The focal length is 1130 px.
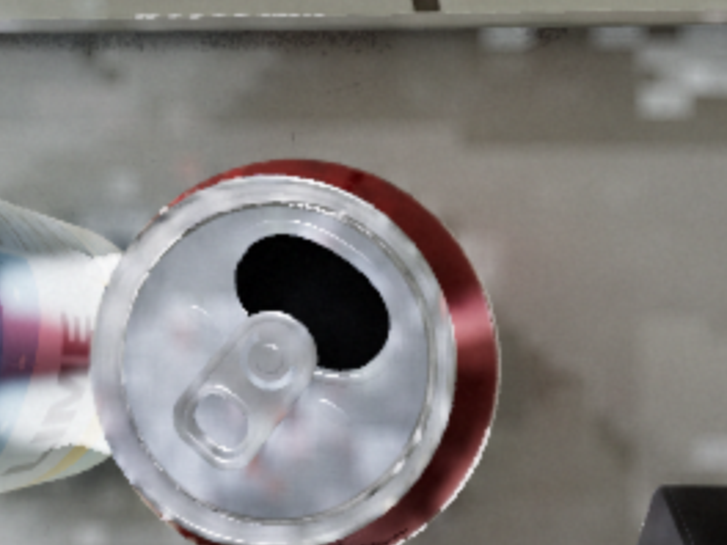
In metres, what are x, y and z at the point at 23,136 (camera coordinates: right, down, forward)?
(-0.093, -0.037, 0.300)

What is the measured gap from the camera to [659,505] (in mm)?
109

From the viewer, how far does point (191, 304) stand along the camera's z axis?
0.556 ft

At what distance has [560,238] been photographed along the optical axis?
11.10 inches

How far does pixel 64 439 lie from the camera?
23.2 centimetres

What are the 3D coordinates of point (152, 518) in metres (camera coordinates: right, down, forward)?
(-0.054, 0.063, 0.288)

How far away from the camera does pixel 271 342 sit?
166mm

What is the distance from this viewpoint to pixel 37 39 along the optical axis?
11.91 inches

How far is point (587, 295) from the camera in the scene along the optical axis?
0.280 metres

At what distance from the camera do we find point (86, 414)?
236 millimetres

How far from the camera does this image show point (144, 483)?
0.164 metres

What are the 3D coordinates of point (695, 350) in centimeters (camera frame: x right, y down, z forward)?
(7.7, 1.8, 27.6)
